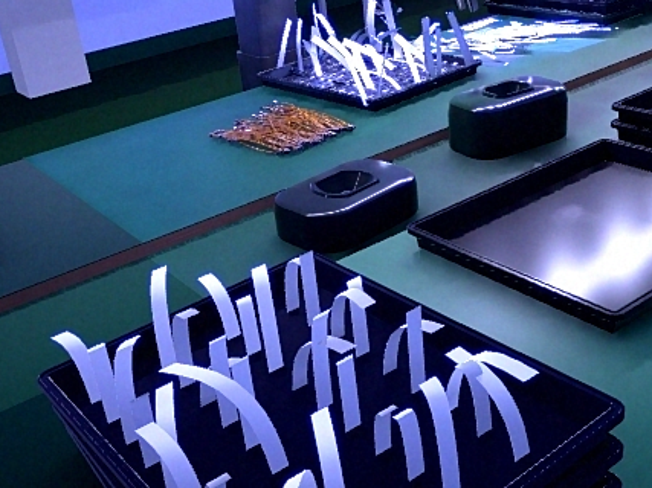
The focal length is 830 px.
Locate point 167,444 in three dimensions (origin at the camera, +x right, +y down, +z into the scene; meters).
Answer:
(-0.122, 0.154, 0.632)

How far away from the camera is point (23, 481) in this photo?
786 millimetres

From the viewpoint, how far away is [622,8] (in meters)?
2.087

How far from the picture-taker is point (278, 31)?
2.420 m

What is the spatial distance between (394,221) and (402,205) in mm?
28

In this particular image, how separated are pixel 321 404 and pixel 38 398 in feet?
1.181

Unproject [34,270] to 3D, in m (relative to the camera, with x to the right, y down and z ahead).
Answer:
(-0.425, 0.039, 1.196)

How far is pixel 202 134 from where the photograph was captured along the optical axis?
1674 millimetres

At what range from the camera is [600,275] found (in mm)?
1004

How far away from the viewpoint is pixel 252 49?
2.450 m

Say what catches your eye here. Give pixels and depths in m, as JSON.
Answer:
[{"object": "electronic components", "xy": [405, 73], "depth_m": 1.836}, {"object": "black housing", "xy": [342, 211], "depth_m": 1.171}, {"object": "black tray", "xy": [267, 77], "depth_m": 1.911}]

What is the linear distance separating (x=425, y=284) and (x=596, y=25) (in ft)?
4.332

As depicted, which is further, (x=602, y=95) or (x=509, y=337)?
(x=602, y=95)

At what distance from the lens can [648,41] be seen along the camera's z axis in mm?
1916

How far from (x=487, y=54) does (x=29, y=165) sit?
1.063m

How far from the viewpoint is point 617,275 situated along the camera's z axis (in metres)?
1.000

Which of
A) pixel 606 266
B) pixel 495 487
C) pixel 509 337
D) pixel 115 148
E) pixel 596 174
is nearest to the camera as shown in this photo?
pixel 495 487

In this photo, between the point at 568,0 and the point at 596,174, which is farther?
the point at 568,0
